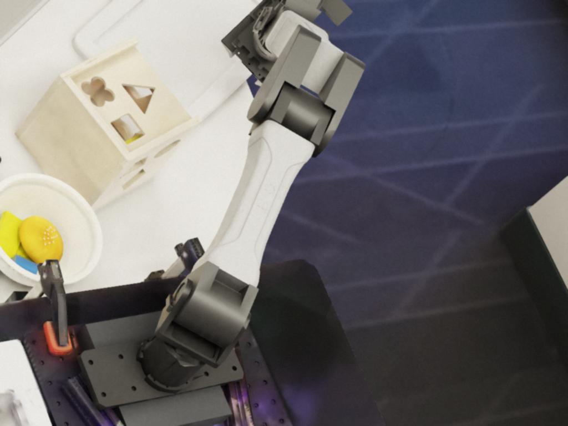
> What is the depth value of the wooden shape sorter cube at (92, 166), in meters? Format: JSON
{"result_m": 2.65}
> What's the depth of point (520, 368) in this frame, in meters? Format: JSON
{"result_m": 4.03}
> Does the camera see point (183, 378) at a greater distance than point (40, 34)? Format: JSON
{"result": false}
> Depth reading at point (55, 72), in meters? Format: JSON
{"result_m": 2.81}
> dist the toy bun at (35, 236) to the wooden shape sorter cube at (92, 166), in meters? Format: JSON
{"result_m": 0.12}
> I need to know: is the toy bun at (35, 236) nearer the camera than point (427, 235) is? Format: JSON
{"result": true}
